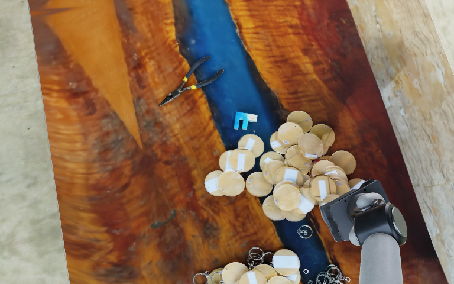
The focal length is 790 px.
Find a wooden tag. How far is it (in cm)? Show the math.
Pixel: (326, 184)
Edge pixels: (316, 176), (326, 195)
Size in the image = sqrt((326 - 316)^2 + (195 - 176)^2) = 21 px
True size: about 4.0 cm
Distance from the camera = focal length * true size / size in the image = 790 * 4.0 / 21 = 150.5 cm
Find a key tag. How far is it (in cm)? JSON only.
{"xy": [232, 274], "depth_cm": 138.6}
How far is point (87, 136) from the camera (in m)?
1.491
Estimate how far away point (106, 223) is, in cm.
141.6
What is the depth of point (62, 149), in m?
1.474
